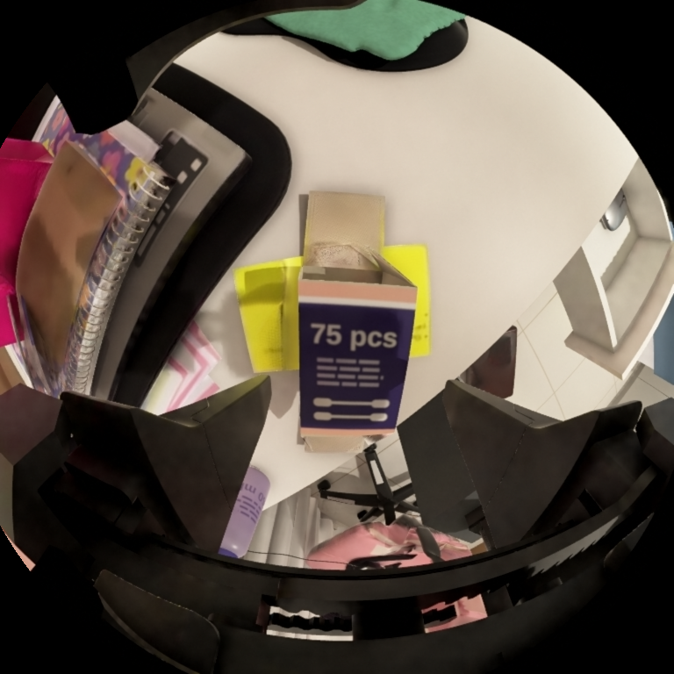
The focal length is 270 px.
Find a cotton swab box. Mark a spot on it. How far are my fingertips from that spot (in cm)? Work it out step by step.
Where the fingertips would meet: pixel (359, 390), depth: about 11.0 cm
Cotton swab box: pixel (350, 380), depth: about 12.9 cm
Forward = object depth - fingertip depth = 12.9 - 11.0 = 1.9 cm
Right of the fingertips: about -0.3 cm
Down from the fingertips: about -0.1 cm
Straight-line distance = sqrt(forward^2 + right^2 + down^2) = sqrt(1.9^2 + (-0.3)^2 + (-0.1)^2) = 1.9 cm
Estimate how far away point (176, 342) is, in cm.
17.6
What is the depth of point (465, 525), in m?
0.262
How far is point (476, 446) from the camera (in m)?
0.080
